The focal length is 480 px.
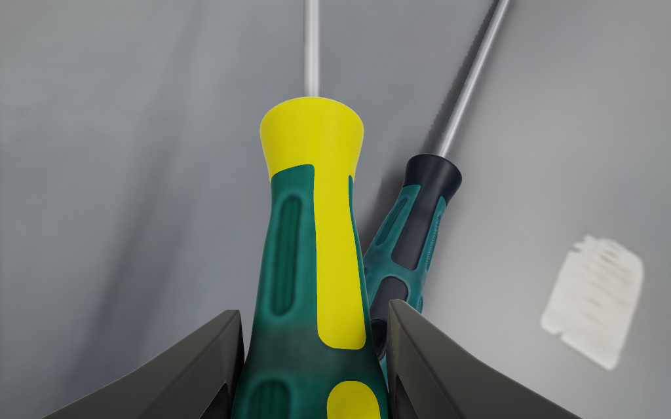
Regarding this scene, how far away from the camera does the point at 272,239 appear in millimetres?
97

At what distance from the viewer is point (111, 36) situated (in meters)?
0.230

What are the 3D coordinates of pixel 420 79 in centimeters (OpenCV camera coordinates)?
(4.4, -6.8, 25.1)

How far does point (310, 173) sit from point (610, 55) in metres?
0.256

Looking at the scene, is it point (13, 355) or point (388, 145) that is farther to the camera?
point (388, 145)

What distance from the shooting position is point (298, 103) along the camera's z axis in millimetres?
105

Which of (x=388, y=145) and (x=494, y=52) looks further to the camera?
(x=494, y=52)

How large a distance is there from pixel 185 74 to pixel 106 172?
6.0 centimetres

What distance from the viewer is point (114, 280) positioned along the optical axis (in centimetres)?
19.3

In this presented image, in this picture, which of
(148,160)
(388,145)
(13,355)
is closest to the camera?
(13,355)

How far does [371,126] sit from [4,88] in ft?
0.548

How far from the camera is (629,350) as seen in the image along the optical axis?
8.60 inches

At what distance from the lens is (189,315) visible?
0.193 m

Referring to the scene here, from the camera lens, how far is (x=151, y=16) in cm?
23.8

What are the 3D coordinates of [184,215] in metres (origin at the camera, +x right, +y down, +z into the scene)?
(-0.065, 0.002, 0.207)

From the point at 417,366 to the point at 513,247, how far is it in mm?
177

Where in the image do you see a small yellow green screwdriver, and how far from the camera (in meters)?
(296, 359), 0.082 meters

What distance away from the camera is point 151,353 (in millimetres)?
186
